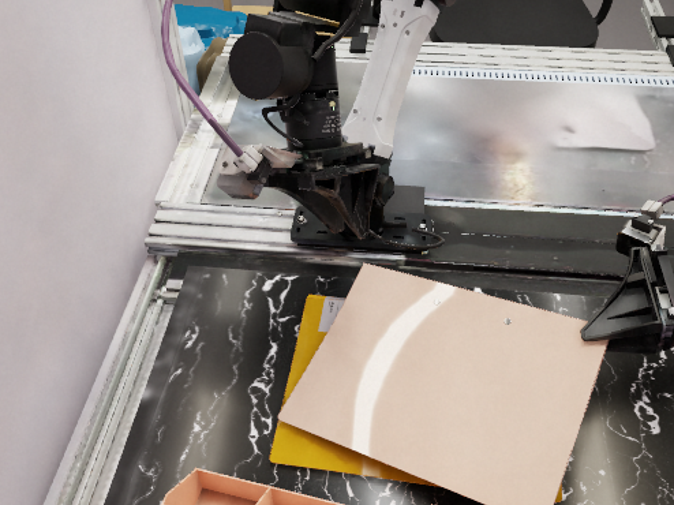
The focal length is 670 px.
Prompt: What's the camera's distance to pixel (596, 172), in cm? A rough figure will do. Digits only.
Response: 108

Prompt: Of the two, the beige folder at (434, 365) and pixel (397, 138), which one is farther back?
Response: pixel (397, 138)

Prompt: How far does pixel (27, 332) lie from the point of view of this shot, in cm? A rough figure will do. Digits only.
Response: 73

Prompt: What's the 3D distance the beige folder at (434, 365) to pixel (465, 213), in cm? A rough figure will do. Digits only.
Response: 31

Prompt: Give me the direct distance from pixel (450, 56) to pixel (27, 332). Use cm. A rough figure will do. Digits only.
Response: 95

